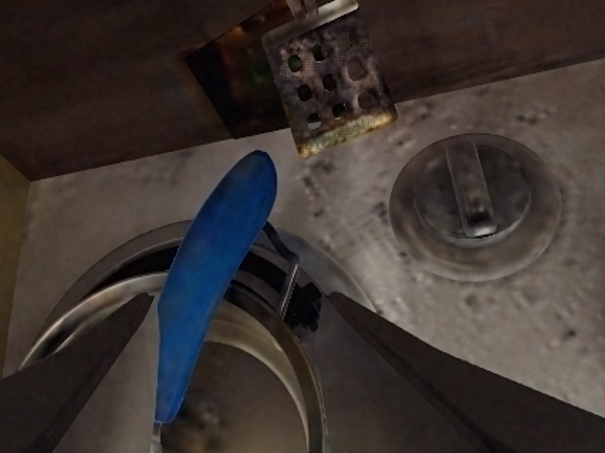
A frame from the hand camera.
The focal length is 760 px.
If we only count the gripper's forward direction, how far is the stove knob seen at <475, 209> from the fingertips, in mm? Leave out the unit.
93
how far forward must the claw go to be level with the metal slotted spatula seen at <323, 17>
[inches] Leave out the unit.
3.7
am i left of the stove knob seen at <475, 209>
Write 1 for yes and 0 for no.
1
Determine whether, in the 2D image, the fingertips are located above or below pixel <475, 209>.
below
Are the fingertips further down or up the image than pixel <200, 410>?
up
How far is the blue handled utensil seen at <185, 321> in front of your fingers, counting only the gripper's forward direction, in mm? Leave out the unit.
53
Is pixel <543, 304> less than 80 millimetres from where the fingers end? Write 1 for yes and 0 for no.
0
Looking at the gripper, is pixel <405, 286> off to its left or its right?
right
